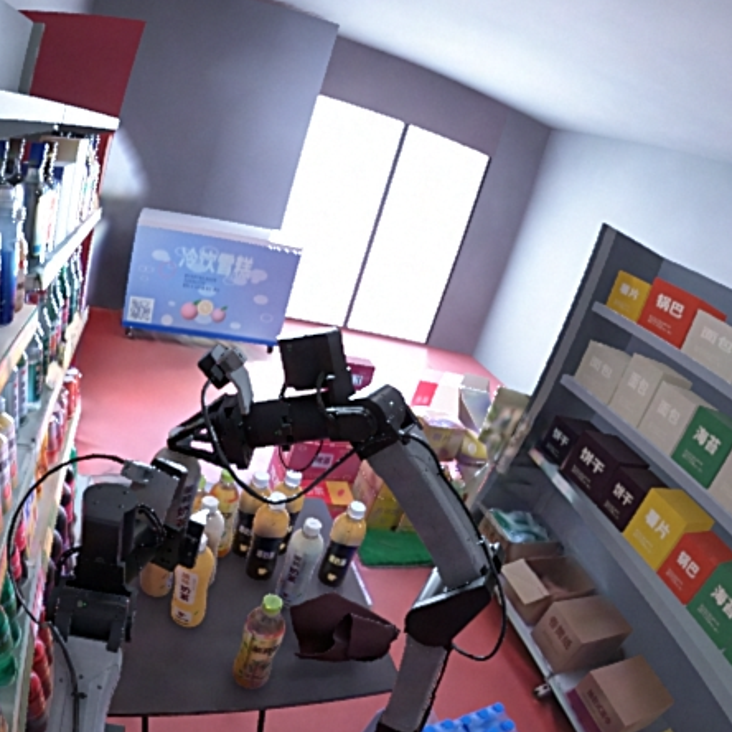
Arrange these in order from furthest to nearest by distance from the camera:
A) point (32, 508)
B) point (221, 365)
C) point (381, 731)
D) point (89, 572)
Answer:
point (32, 508) → point (381, 731) → point (221, 365) → point (89, 572)

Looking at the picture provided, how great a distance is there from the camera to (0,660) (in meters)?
0.691

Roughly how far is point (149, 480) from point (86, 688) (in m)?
0.250

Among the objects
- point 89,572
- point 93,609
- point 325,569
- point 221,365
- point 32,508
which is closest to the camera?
point 93,609

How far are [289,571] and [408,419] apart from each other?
512 millimetres

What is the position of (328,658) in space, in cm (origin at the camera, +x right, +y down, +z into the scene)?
(-5.3, 48.2, 76.6)

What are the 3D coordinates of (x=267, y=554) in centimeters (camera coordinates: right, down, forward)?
(-19.2, 37.3, 97.1)

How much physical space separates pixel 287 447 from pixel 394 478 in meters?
0.133

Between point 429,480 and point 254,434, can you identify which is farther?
point 254,434

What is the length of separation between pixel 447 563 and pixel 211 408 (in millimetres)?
333

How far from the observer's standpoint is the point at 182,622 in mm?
826

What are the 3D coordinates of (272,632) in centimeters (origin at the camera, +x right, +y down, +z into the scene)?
(-13.5, 40.0, 70.4)

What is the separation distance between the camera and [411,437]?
53.4cm

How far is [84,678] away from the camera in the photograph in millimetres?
331

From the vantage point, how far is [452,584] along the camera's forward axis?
0.542 m

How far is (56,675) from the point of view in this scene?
0.324m

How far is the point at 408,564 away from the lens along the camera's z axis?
2.291m

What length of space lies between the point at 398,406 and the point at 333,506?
1749 mm

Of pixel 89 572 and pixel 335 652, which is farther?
pixel 335 652

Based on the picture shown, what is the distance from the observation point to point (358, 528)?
3.258ft

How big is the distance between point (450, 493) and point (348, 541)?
0.496 m

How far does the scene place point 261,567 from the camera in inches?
38.64

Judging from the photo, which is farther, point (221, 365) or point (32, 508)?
point (32, 508)
